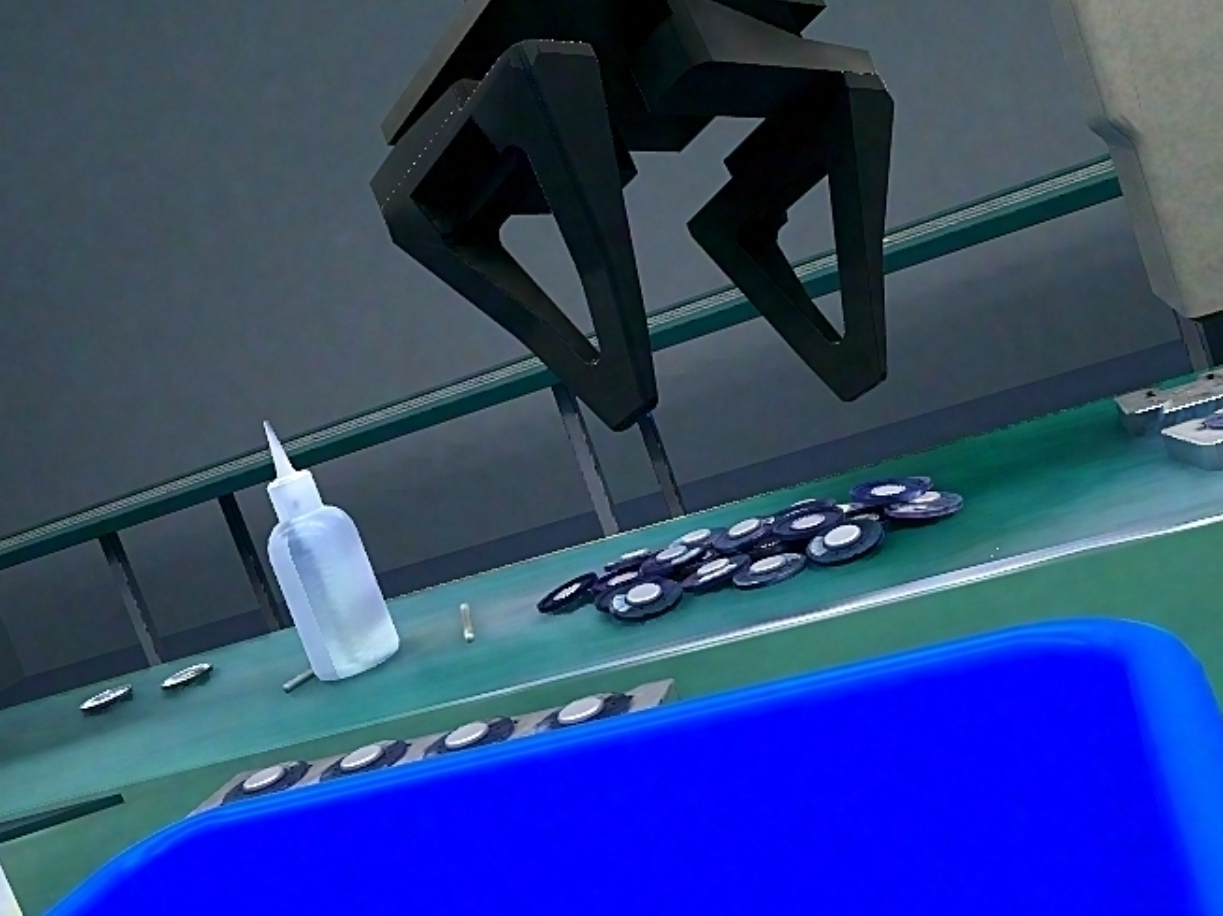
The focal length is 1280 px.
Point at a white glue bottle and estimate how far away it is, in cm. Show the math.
Location: (311, 586)
Opposite edges: (302, 516), (361, 670)
Size in the image = sqrt((361 - 302)^2 + (670 - 516)^2) = 165 px
Real size: about 9.3 cm
Depth = focal length * real size / size in the image = 1280 * 9.3 / 165 = 72.1 cm
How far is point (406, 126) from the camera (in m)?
0.316
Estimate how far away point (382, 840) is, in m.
0.205
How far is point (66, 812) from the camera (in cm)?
63.9
